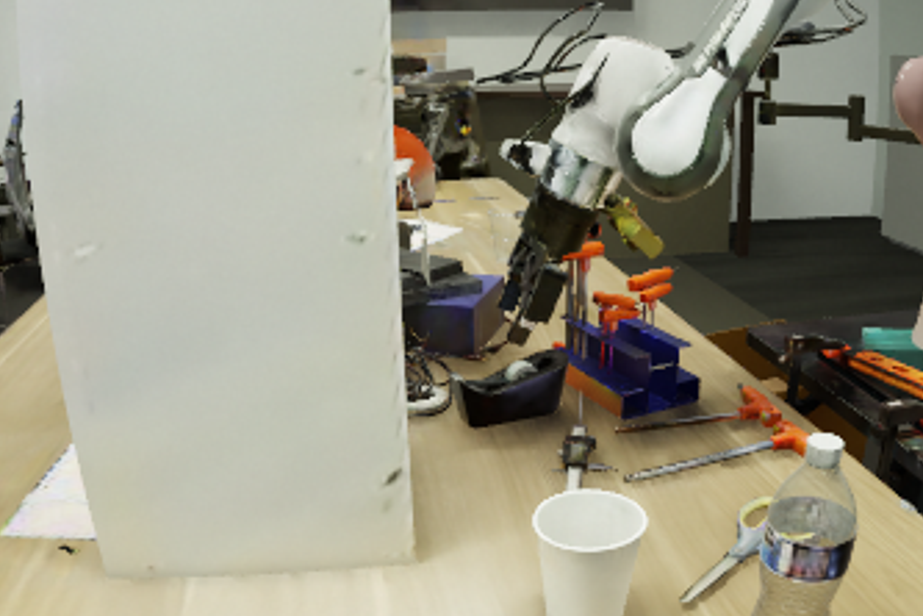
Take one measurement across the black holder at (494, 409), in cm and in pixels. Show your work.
True span ≈ 14.0 cm
Edge pixels: (457, 403), (565, 377)
Apparent span = √((565 - 457)² + (403 - 377)²) = 111 px
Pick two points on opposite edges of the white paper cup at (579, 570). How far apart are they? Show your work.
True span ≈ 7.1 cm
Edge pixels: (540, 570), (634, 570)
Apparent span = 634 - 540 = 94 px
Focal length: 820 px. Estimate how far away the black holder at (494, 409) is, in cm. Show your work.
Depth = focal length · true span / apparent span = 820 · 14.0 / 111 = 103.4 cm
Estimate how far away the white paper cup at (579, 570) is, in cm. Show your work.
Depth = focal length · true span / apparent span = 820 · 7.1 / 94 = 61.9 cm
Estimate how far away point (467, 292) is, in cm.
125.7
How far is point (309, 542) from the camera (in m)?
0.704
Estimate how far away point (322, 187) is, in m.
0.624
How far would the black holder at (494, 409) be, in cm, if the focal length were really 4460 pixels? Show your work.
Depth = focal length · true span / apparent span = 4460 · 14.0 / 111 = 562.5 cm
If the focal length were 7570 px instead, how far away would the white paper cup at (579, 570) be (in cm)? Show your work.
Depth = focal length · true span / apparent span = 7570 · 7.1 / 94 = 571.8 cm
